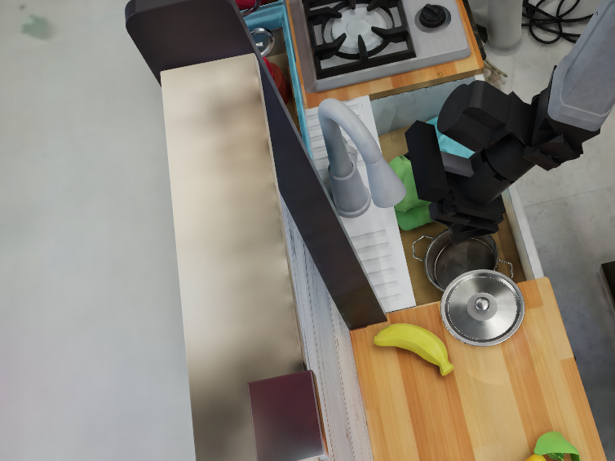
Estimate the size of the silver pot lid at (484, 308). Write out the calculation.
Physical span ≈ 9.9 cm
Endpoints: (440, 308), (525, 308)
Span in the image = 525 - 440 = 85 px
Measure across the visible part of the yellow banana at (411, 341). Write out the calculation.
Physical span ≈ 8.2 cm
Endpoints: (383, 328), (447, 358)
Span in the image = sqrt((447 - 383)^2 + (358 - 328)^2) = 71 px
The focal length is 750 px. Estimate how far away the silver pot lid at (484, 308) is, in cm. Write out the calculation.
Distance from the camera = focal length * physical span / span in the image = 750 * 9.9 / 85 = 87.4 cm
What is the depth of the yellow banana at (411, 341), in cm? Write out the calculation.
Distance from the camera = focal length * physical span / span in the image = 750 * 8.2 / 71 = 86.6 cm
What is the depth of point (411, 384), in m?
0.862
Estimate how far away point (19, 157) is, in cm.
178.5
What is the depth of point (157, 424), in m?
1.488
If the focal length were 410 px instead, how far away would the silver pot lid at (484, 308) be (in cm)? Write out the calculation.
Distance from the camera = focal length * physical span / span in the image = 410 * 9.9 / 85 = 47.8 cm
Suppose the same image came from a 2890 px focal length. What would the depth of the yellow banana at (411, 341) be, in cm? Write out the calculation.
Distance from the camera = focal length * physical span / span in the image = 2890 * 8.2 / 71 = 333.8 cm
